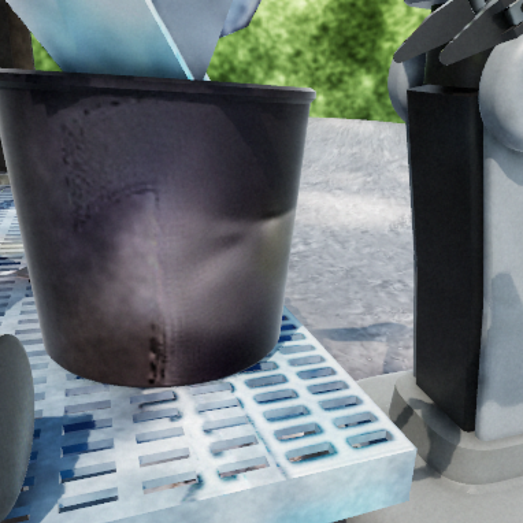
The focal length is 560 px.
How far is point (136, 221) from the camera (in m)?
0.297
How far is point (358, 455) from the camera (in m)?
0.294
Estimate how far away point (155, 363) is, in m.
0.335
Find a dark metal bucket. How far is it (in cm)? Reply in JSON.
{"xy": [200, 182], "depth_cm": 29.8}
